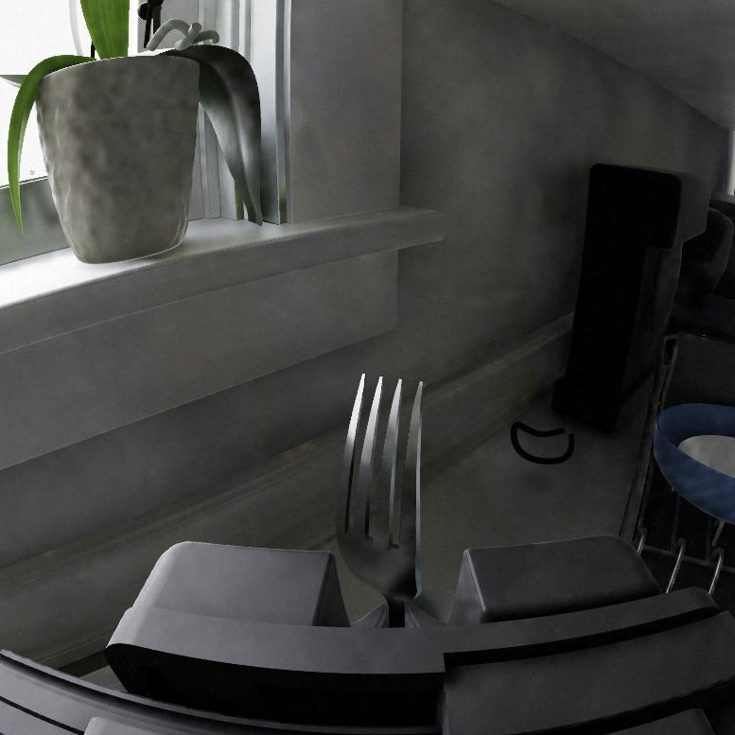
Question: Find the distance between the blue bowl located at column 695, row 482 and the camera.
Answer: I'd say 10.5 inches.

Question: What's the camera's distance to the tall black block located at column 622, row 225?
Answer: 16.7 inches from the camera.

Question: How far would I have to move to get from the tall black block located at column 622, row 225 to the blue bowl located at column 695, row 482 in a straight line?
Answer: About 11.0 inches apart.

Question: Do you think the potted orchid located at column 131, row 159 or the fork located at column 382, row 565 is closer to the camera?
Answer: That would be the fork.

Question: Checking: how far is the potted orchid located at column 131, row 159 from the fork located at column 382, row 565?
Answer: About 8.2 inches, straight-line.

